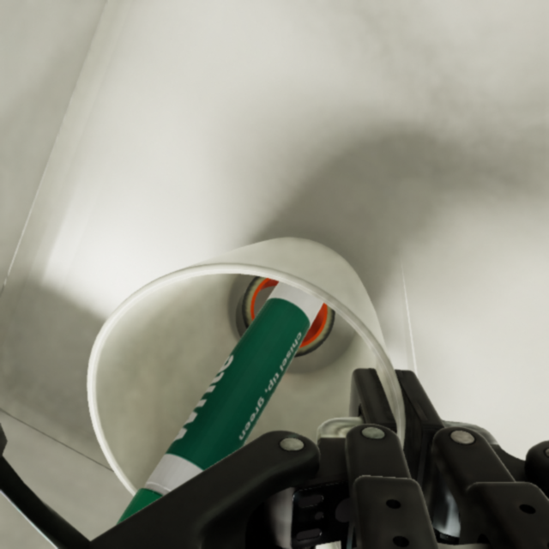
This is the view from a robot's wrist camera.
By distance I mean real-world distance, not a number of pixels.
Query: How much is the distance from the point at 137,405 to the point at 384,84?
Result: about 15.1 centimetres
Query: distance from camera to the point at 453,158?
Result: about 22.9 centimetres
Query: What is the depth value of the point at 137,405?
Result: about 18.5 centimetres
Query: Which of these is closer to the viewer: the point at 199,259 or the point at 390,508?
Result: the point at 390,508
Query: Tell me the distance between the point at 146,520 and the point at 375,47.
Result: about 19.1 centimetres
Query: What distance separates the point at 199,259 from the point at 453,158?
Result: about 11.4 centimetres
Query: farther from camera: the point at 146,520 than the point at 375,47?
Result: no
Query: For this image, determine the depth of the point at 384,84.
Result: about 22.7 centimetres
